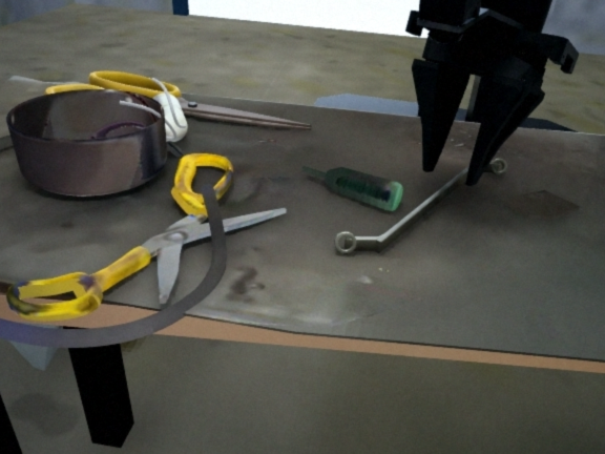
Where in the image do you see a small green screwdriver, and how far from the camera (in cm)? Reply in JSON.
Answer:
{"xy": [372, 185], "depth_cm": 37.6}

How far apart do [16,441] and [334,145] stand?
15.37 inches

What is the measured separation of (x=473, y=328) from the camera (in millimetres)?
266

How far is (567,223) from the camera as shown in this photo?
379 millimetres

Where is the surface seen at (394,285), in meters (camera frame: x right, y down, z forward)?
(0.053, 0.034, 0.301)

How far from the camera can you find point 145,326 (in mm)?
253

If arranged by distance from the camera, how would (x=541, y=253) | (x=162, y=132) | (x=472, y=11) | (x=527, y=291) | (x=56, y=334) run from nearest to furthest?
(x=56, y=334) < (x=472, y=11) < (x=527, y=291) < (x=541, y=253) < (x=162, y=132)

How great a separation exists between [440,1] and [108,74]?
0.42 metres

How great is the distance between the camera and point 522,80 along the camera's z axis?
0.31 meters

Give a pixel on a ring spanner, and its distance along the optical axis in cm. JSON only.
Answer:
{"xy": [373, 241], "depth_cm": 32.6}

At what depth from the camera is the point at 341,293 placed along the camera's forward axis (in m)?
0.29

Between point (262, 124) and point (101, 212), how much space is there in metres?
0.19

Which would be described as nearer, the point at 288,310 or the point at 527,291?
the point at 288,310

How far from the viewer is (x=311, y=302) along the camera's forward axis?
280 mm

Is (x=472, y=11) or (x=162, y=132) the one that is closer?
(x=472, y=11)

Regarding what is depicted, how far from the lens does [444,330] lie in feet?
0.86

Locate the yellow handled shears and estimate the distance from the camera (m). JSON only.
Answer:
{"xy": [136, 259], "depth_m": 0.294}

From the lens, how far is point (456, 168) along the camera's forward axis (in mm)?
449

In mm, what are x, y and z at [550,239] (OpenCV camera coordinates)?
(174, 9, 359)

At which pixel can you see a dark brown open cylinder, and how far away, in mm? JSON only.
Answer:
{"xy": [92, 128], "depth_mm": 444}

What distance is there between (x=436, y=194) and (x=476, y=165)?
0.04 meters
